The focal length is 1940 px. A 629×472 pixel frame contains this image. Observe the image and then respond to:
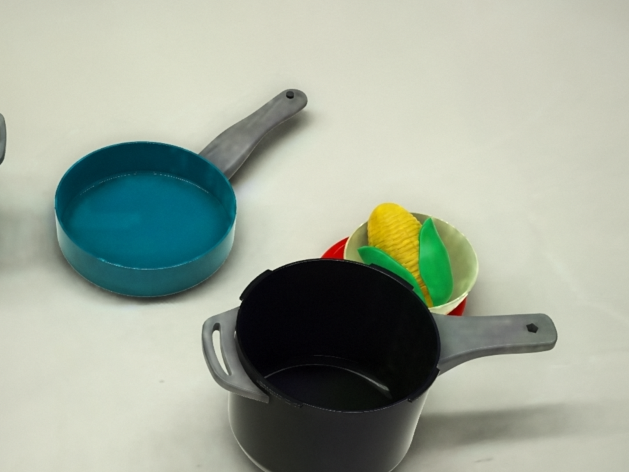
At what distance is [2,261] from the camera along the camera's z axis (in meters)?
1.207

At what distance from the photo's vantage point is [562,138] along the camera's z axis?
1.319 meters

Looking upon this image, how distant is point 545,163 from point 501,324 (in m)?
0.227

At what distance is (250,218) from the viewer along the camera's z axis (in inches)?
49.08

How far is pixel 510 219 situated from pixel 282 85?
19.2 cm

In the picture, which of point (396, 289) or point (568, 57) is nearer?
point (396, 289)

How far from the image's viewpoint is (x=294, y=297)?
1124 millimetres

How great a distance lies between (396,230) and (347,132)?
6.31 inches

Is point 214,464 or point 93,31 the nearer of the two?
point 214,464

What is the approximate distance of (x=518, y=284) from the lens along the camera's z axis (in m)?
1.221

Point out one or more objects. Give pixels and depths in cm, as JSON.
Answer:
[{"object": "black saucepan", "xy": [312, 346], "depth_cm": 115.9}, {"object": "teal frying pan", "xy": [171, 200], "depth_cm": 125.1}]

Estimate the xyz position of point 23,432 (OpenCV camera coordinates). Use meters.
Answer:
(-0.167, 0.113, 1.115)

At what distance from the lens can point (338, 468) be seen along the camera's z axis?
1071 mm

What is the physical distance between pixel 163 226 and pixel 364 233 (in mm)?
134

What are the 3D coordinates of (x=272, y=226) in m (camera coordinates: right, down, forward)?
(-0.027, -0.006, 1.243)

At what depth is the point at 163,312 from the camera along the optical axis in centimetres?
118.6

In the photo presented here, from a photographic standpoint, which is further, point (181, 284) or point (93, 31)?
point (93, 31)

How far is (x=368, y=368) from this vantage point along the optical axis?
3.800 feet
